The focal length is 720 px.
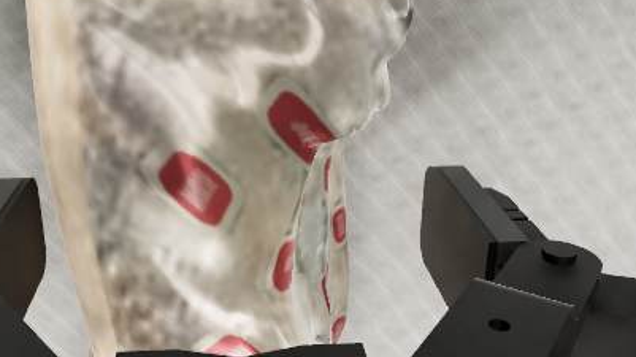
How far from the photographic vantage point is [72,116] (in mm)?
141

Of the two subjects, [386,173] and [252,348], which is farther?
[386,173]

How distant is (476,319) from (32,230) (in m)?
0.092

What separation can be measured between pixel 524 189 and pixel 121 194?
0.408 feet

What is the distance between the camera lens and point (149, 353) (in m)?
0.089

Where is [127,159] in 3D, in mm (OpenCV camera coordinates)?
(-38, -4, 140)

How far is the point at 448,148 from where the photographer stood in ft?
0.685

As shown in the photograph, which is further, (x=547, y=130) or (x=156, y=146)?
(x=547, y=130)

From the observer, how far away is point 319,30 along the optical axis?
0.140 metres

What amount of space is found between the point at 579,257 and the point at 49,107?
0.104 meters

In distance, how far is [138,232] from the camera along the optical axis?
0.143 m

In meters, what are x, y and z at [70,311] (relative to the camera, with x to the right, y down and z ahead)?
(-0.074, 0.040, 0.212)

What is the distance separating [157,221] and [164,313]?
0.020m

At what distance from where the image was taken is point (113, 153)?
14.0 centimetres

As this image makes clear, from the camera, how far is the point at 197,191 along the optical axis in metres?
0.141

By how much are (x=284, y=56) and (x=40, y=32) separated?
0.050 meters

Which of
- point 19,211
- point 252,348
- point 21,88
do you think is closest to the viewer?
point 19,211

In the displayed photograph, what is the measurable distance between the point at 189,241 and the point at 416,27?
0.090 m

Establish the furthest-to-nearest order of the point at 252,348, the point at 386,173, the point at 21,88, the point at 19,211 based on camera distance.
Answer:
1. the point at 386,173
2. the point at 21,88
3. the point at 252,348
4. the point at 19,211

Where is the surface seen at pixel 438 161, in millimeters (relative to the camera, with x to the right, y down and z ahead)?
(34, -5, 210)

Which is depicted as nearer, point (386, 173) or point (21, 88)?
point (21, 88)

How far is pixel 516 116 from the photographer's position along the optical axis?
8.18 inches

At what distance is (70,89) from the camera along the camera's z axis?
140 mm
